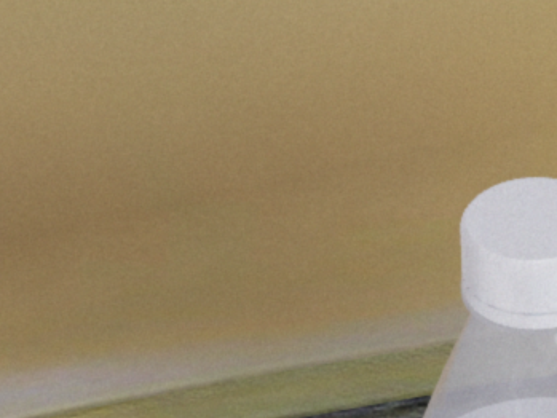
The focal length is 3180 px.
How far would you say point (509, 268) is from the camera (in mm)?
650

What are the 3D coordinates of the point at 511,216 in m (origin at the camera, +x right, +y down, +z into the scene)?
(0.048, 0.002, 0.661)

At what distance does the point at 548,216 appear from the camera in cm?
66.0

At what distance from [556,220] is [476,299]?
0.023 meters

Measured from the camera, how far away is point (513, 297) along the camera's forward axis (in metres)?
0.654

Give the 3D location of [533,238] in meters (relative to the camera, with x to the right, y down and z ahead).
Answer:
(0.053, 0.006, 0.654)

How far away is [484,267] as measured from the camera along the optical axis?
0.654m

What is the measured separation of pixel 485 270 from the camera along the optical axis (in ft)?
2.145

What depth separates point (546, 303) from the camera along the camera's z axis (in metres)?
0.653

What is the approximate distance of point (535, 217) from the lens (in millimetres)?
659

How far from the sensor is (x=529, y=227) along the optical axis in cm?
65.7

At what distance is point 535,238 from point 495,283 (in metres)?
0.012

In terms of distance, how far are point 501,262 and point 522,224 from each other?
0.012m

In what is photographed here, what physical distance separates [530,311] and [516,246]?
0.56 inches

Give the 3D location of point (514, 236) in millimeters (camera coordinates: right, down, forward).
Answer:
(49, 6, 655)

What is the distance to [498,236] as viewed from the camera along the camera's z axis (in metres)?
0.655
